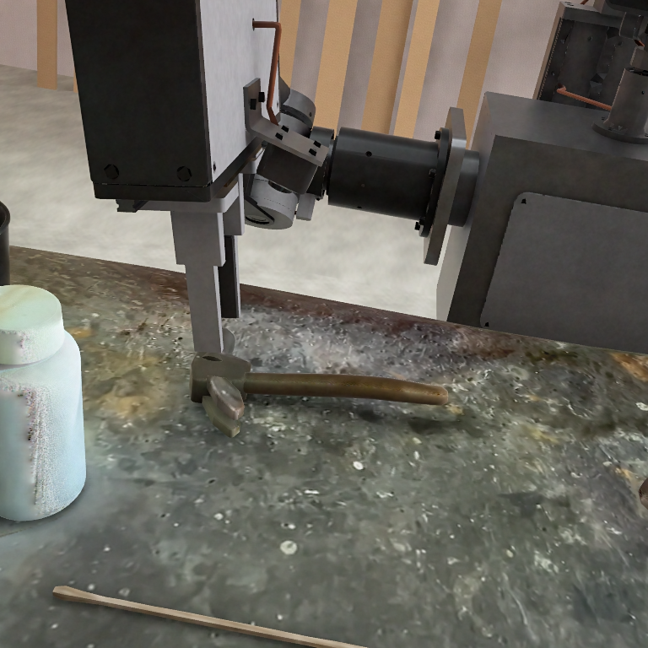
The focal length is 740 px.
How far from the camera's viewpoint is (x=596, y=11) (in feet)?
2.990

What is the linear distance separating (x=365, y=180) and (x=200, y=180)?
597 millimetres

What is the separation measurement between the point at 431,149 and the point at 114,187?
63.0cm

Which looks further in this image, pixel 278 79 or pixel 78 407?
pixel 78 407

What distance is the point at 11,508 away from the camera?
18.74 inches

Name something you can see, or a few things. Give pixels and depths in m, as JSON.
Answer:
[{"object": "thin pale wooden stick", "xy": [285, 636], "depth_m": 0.436}]

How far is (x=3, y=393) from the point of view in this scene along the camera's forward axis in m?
0.427

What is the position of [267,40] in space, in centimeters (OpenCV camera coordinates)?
(-2.7, -13.5, 35.3)

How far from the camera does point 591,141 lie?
783 mm

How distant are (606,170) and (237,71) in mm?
567

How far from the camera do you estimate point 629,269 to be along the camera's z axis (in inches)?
31.80

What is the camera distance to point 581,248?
0.802m

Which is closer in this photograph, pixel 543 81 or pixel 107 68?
pixel 107 68

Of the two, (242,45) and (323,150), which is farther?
(323,150)

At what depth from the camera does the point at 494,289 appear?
84.1 centimetres

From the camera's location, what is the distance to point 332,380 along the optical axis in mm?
609

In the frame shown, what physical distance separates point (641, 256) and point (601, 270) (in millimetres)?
43

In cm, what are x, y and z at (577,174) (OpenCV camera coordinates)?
(26.2, -15.5, 76.5)
